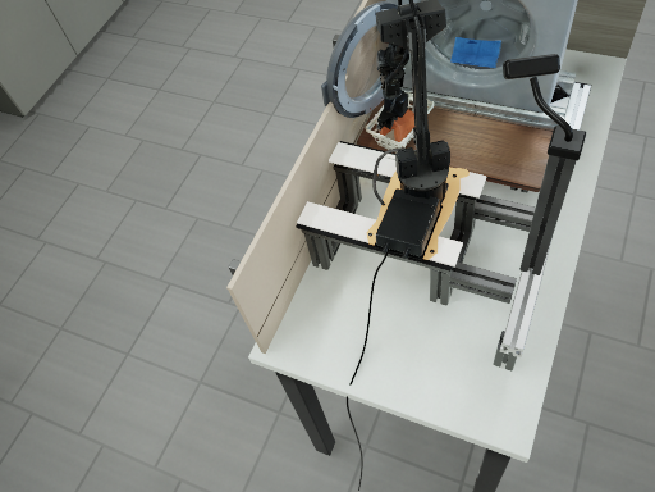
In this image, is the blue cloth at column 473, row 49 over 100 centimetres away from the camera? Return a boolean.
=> True
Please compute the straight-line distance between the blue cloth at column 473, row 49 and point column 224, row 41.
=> 199 centimetres.
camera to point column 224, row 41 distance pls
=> 311 centimetres.
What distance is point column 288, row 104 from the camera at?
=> 281 centimetres.
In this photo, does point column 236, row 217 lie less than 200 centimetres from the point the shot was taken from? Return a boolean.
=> False
